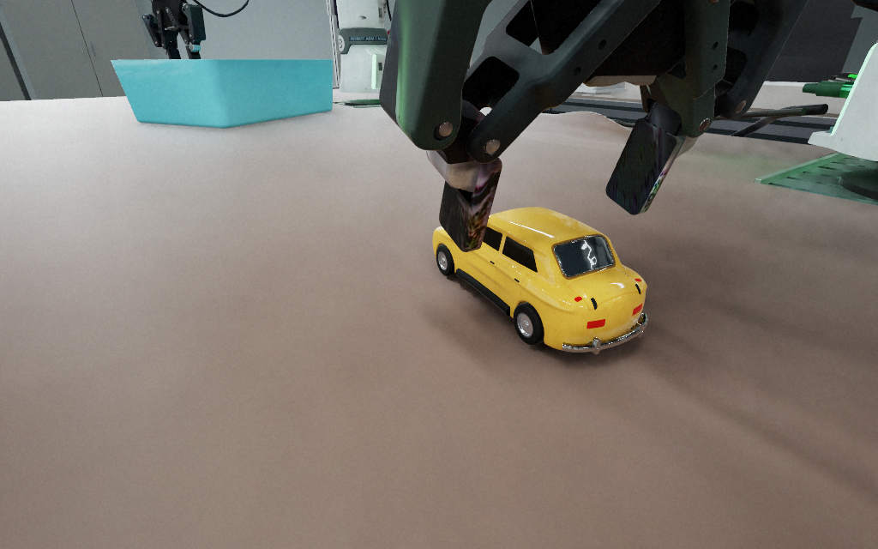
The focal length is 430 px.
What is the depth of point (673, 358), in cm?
16.2
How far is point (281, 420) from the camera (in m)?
0.135
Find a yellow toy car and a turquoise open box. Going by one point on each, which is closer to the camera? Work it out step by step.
Yellow toy car: at (571, 306), depth ~ 14.9 cm
Turquoise open box: at (257, 95), depth ~ 74.8 cm
Depths: 14.9 < 74.8
Closer to the camera: yellow toy car
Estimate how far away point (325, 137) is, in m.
0.628
